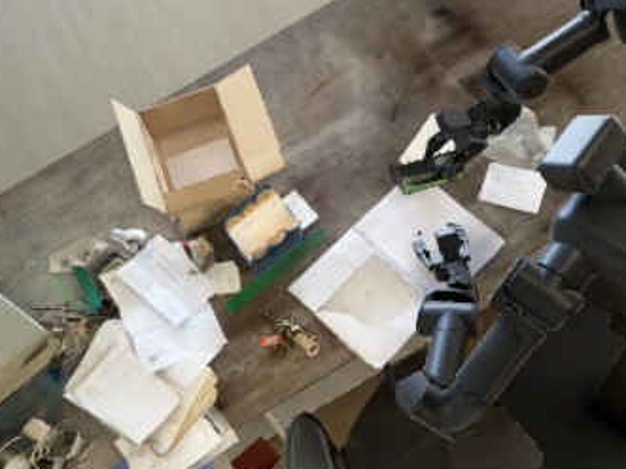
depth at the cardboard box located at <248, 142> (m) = 2.51
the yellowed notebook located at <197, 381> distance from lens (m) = 2.44
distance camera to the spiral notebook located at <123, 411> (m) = 2.40
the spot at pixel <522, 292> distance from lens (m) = 1.92
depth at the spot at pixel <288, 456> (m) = 2.35
